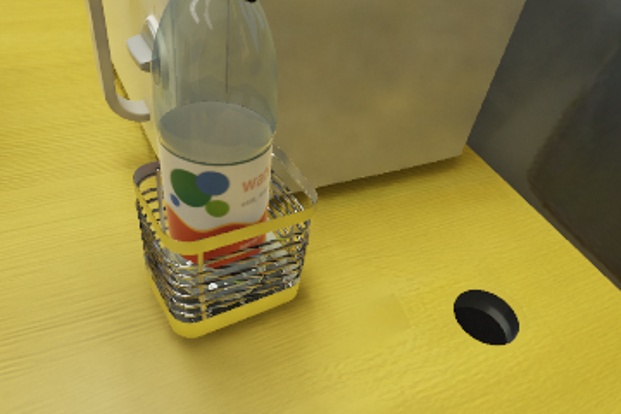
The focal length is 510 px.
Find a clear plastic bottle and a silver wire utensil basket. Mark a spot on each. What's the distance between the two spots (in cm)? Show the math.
Clear plastic bottle: at (195, 137), depth ≈ 24.8 cm
Silver wire utensil basket: at (195, 319), depth ≈ 36.3 cm
Offset across the image ≈ 11.0 cm
Depth offset = 36.3 − 24.8 = 11.5 cm
Distance = √(offset across the image² + depth offset²) = √(11.0² + 11.5²) = 15.9 cm
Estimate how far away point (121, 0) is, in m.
0.41
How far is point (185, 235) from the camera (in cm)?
30.4
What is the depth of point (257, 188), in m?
0.29
